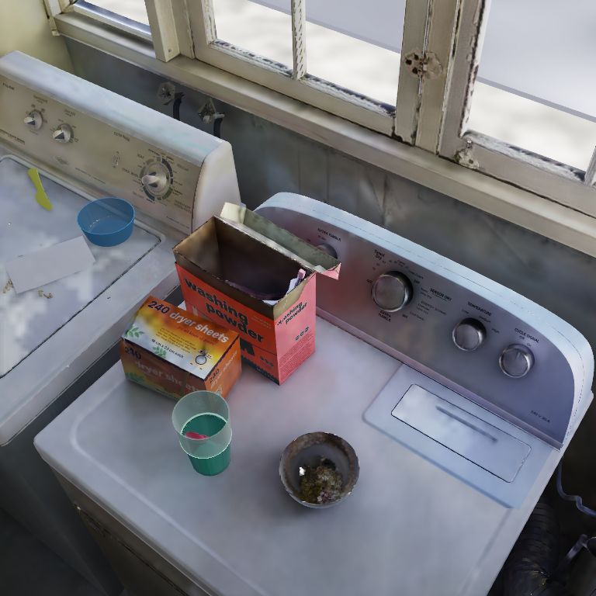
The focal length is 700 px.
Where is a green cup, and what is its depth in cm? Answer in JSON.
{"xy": [215, 420], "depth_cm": 112.4}
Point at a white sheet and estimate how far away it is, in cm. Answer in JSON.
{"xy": [24, 272], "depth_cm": 142.3}
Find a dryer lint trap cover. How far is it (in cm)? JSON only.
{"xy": [434, 421], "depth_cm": 118.0}
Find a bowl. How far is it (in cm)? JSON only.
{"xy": [314, 455], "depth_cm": 113.0}
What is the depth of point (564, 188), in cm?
124.2
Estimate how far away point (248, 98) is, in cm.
152.8
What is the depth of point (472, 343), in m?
1.149
